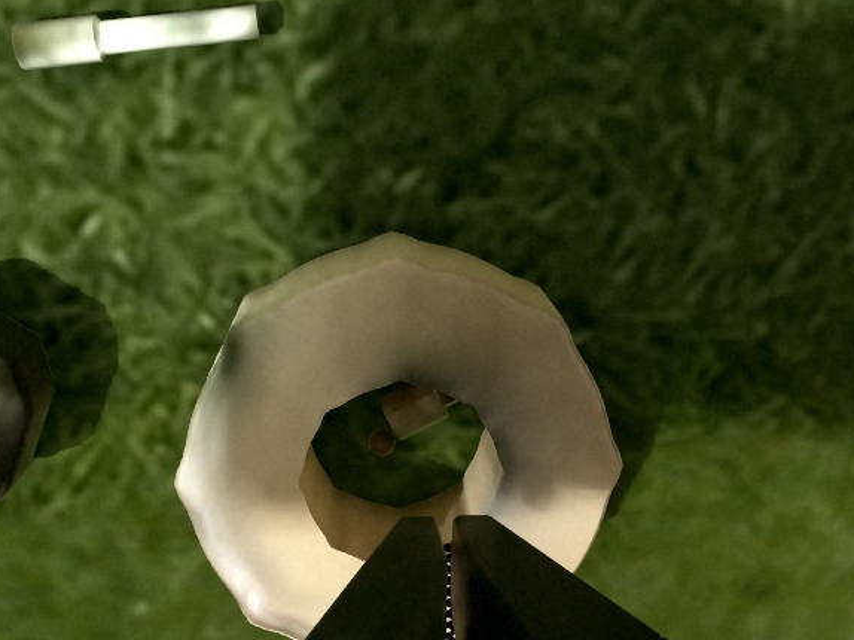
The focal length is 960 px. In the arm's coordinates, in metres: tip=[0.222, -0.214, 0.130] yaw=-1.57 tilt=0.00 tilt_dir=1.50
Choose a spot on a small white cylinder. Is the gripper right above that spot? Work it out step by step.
Small white cylinder: pixel (130, 36)
Going straight down, the gripper lands at: (416, 431)
Error right in the image: about -0.038 m
Error up in the image: about 0.058 m
Image right, in the arm's axes = (cos(yaw), sin(yaw)) = (cos(-1.57), sin(-1.57)) = (0.001, -1.000)
Image up, in the arm's axes = (-sin(yaw), cos(yaw)) = (1.000, 0.001)
Move = error right * image right + error up * image up = -0.038 * (0.001, -1.000) + 0.058 * (1.000, 0.001) = (0.058, 0.038) m
New position = tip + move = (0.222, -0.214) + (0.058, 0.038) = (0.280, -0.176) m
Distance to move = sqrt(0.058^2 + 0.038^2) = 0.069 m
Lined up (within 0.02 m)? 0.069 >= 0.02, so no
